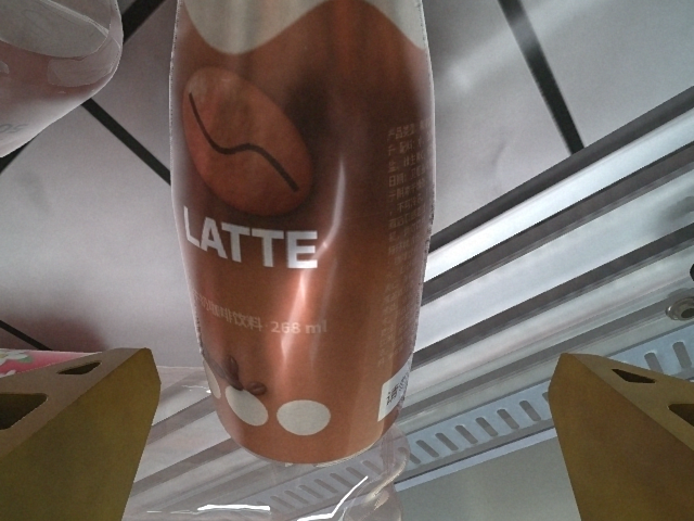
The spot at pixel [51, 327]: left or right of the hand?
Left
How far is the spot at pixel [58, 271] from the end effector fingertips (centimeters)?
11.7 cm
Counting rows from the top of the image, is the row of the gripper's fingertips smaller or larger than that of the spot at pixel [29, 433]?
Smaller
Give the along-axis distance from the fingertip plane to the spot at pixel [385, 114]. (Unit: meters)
0.006 m
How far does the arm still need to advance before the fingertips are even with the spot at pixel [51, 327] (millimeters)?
60 mm
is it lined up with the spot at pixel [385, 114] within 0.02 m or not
No
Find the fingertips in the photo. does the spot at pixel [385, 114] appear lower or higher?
Higher
